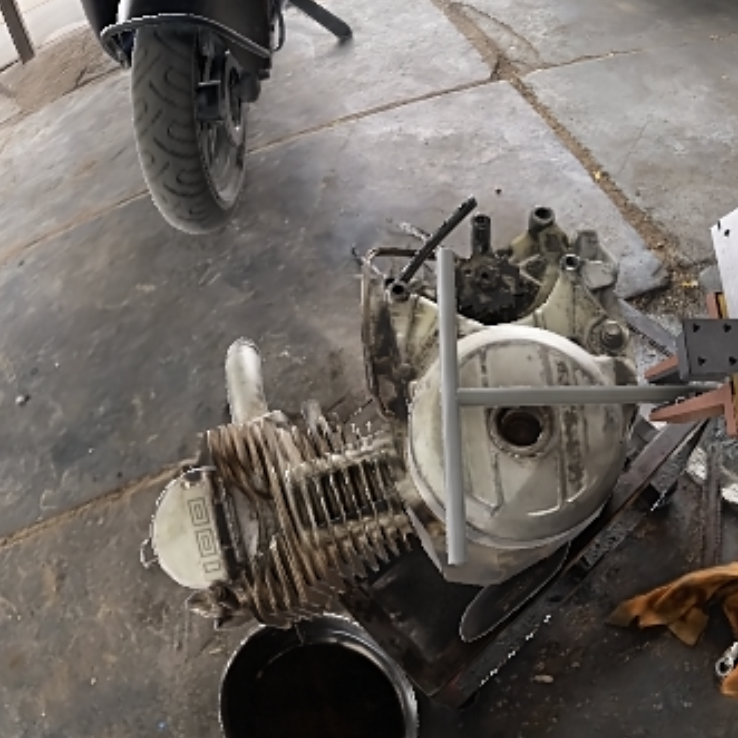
Work out how far the motorcycle engine located at 228,520 is from the camera's viewpoint. Use cm.
It's 44.1 cm away.
depth from camera for the spot at pixel 509,442
Use cm.
Approximately 36.6 cm.
Is the spot at pixel 179,157 in front of the spot at pixel 208,491, as seen from the camera? Reply YES or NO.
NO
What's the depth of the spot at pixel 123,14 in this frame (cm)?
Estimated at 78.0 cm.
How much larger is the depth of the spot at pixel 525,239 than that of the spot at pixel 177,525 (cm)?
Around 7.3 cm deeper.
